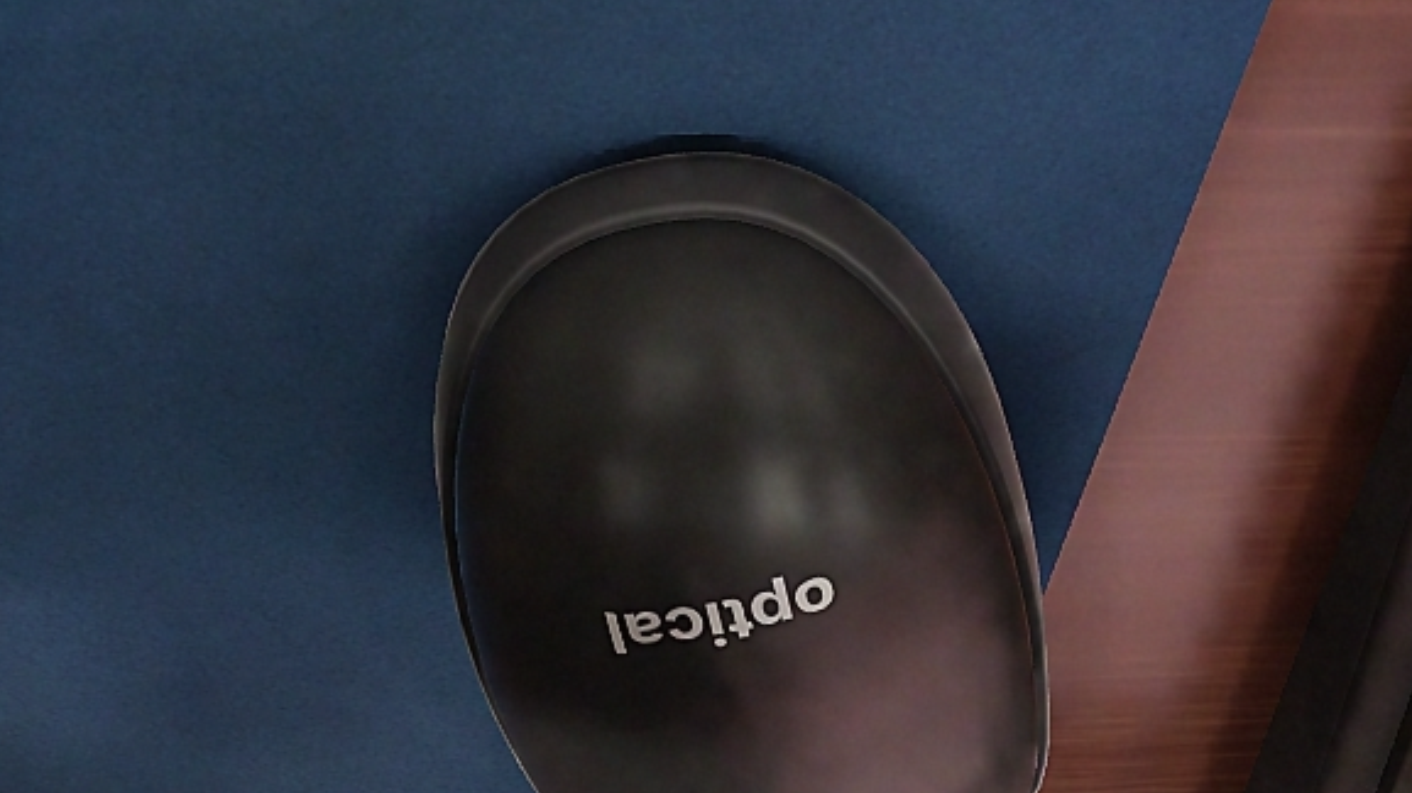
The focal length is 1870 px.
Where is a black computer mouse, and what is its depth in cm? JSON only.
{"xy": [762, 363], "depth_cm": 17.0}
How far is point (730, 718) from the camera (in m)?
0.180
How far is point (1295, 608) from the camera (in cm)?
23.8
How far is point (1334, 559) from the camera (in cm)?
22.5
